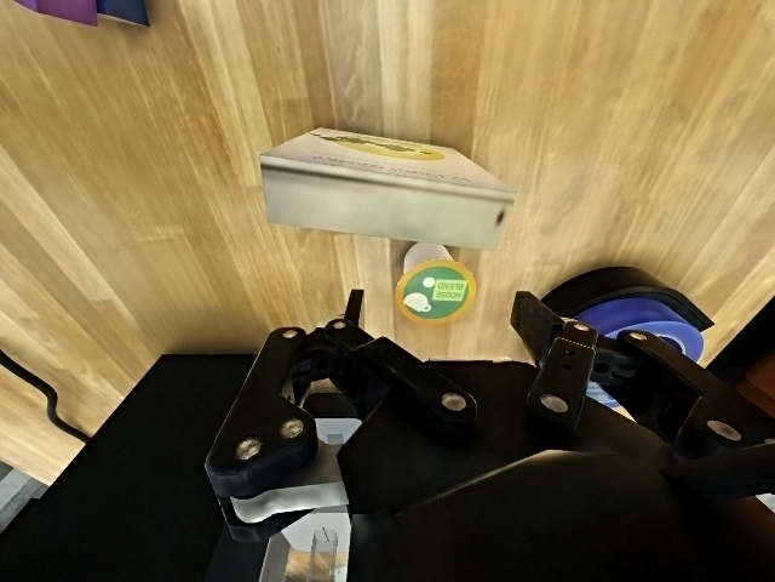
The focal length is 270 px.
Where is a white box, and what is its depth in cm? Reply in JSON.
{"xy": [403, 180], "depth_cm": 8.6}
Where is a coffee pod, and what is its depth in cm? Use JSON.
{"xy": [437, 296], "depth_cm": 17.7}
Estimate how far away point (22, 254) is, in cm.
20.5
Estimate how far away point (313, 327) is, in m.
0.253
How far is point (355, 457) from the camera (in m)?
0.064
